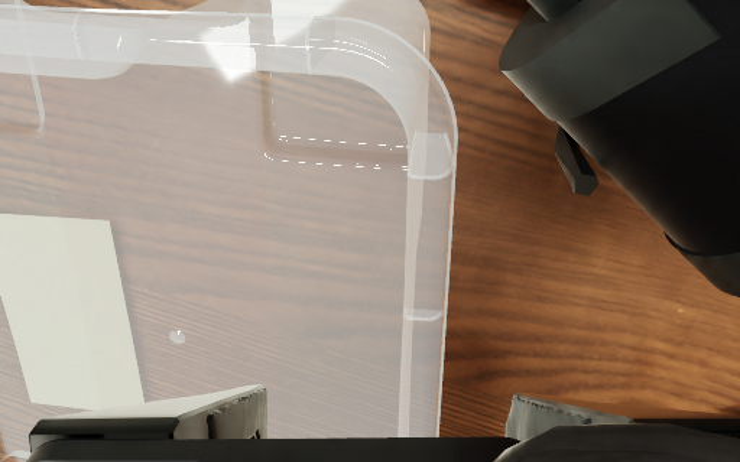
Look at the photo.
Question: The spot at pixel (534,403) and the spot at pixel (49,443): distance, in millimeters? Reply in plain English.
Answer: The distance of the spot at pixel (534,403) from the spot at pixel (49,443) is about 96 millimeters.

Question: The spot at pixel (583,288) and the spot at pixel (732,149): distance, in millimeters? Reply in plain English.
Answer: The distance of the spot at pixel (583,288) from the spot at pixel (732,149) is about 229 millimeters.

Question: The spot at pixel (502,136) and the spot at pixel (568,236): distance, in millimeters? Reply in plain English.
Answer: The distance of the spot at pixel (502,136) from the spot at pixel (568,236) is about 54 millimeters.

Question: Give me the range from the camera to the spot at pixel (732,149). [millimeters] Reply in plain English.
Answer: The estimated depth of the spot at pixel (732,149) from the camera is 130 millimeters.

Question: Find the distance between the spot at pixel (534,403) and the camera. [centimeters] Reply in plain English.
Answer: The distance from the camera to the spot at pixel (534,403) is 16.6 centimeters.

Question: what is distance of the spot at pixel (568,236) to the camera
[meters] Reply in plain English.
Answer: Relative to the camera, the spot at pixel (568,236) sits at a depth of 0.342 meters.

